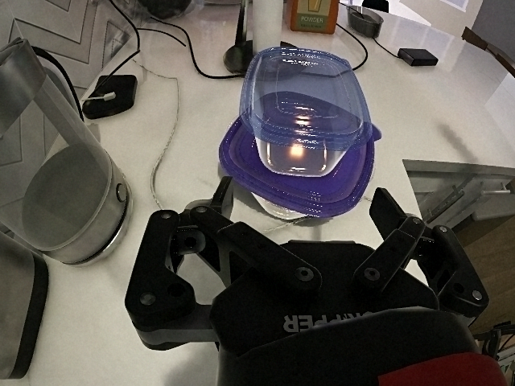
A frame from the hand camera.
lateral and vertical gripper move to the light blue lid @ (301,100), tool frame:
7 mm to the right, 49 mm up.
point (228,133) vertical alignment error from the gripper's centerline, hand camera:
5 mm up.
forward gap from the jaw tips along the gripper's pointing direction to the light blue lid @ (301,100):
69 mm.
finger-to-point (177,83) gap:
387 mm.
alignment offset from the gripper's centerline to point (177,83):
196 mm to the left, 60 mm up.
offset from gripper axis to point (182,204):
127 mm to the left, 80 mm down.
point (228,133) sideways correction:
65 mm to the left.
